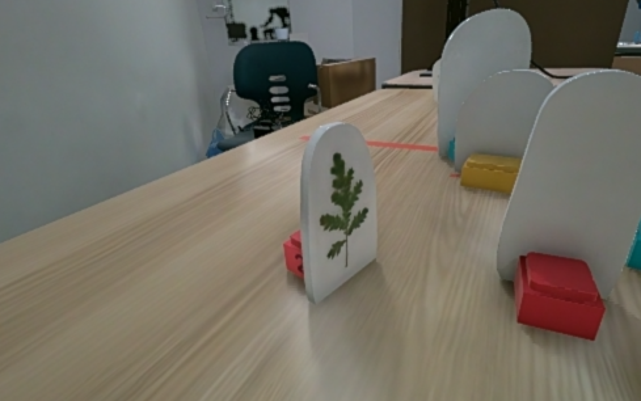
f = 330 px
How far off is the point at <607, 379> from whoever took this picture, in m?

0.130

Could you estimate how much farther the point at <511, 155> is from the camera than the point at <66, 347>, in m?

0.123

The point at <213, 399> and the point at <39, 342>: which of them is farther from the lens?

point at <39, 342>

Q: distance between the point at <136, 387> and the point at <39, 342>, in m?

0.069

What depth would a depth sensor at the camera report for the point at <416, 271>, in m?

0.201

